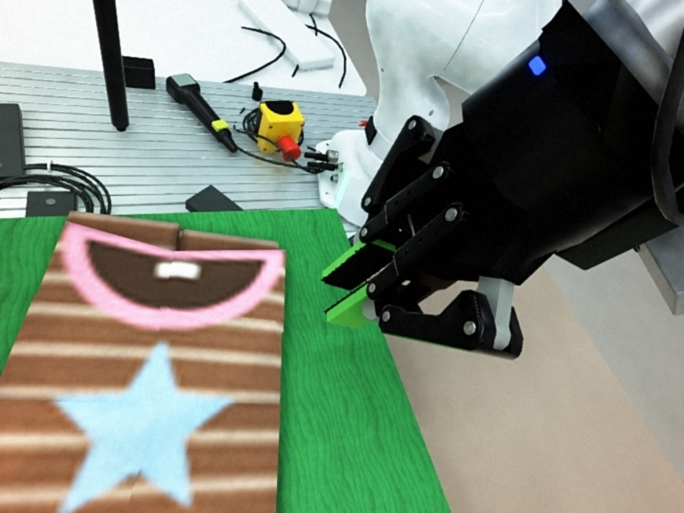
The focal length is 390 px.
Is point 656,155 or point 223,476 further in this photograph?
point 223,476

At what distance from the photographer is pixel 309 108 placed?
34.69 inches

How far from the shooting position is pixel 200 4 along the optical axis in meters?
1.024

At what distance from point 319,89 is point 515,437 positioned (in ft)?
2.837

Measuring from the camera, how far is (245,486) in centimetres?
23.5

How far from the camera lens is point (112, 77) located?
585mm

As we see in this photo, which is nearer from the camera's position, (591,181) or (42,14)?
(591,181)

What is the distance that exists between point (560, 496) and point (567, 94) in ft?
1.540

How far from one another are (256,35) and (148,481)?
1082 mm

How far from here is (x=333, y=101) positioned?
92.7cm

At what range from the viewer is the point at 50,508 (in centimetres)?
20.2

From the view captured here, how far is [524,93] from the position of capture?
12.7cm

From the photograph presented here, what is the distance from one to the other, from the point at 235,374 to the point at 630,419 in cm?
53.7

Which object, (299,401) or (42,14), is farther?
(42,14)

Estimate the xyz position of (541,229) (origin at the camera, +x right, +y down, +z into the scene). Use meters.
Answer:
(0.069, -0.009, 0.137)

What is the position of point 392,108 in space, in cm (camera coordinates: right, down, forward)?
(7.1, -21.0, 55.6)

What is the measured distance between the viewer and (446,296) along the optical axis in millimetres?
534
